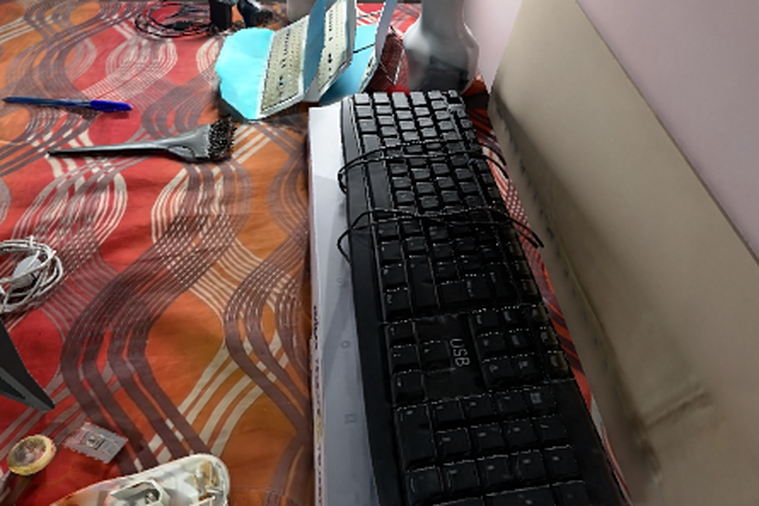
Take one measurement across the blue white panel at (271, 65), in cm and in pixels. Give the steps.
Physical size ≈ 13.9 cm
Edge pixels: (220, 87), (325, 43)
Size in the image = √((325 - 220)² + (87 - 43)²) = 114 px
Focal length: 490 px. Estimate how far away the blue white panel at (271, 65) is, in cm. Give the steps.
Distance = focal length × physical size / size in the image = 490 × 13.9 / 114 = 59.7 cm
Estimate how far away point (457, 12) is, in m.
0.581
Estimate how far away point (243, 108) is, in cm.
57.3
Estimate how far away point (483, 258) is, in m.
0.382
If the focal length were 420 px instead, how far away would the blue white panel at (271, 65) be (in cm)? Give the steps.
Distance = focal length × physical size / size in the image = 420 × 13.9 / 114 = 51.2 cm
